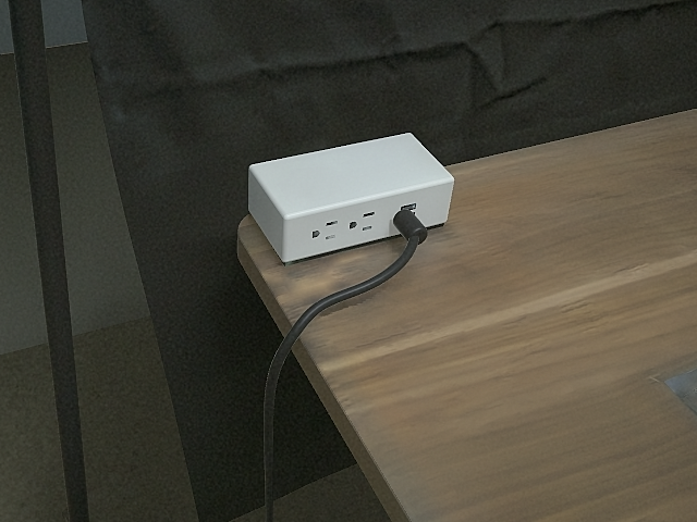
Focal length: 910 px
Quick one: depth of the point at (503, 406), in m? Answer in JSON. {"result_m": 0.579}
the depth at the white box @ (331, 210), in m? Answer in JSON. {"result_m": 0.644}
Is the distance from the camera to the point at (343, 371) smaller than the distance from the camera to the point at (562, 239)? Answer in JSON. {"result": true}
How far is the point at (452, 211) from where the picture was taken, in m? Answer in JSON. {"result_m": 0.728}
The point at (426, 321) closer than the point at (144, 499)? Answer in JSON. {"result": true}
